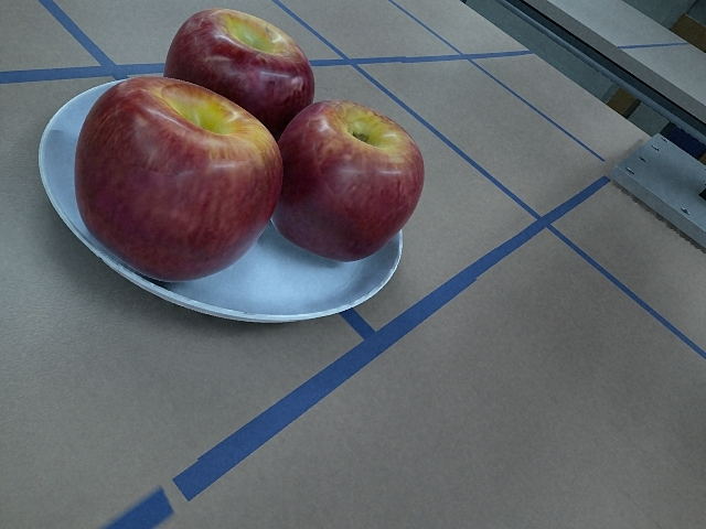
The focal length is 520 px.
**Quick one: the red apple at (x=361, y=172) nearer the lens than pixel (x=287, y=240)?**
Yes.

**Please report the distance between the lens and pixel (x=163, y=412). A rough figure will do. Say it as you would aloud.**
Nineteen centimetres.

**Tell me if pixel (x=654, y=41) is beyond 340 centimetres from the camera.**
No.

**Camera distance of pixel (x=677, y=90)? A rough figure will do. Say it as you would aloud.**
One hundred twenty-four centimetres.

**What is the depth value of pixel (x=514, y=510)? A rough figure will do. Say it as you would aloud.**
Twenty-three centimetres.

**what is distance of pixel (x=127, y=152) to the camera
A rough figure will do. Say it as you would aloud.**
Eighteen centimetres.

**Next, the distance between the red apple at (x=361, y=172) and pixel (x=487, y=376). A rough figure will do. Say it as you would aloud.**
Thirteen centimetres.

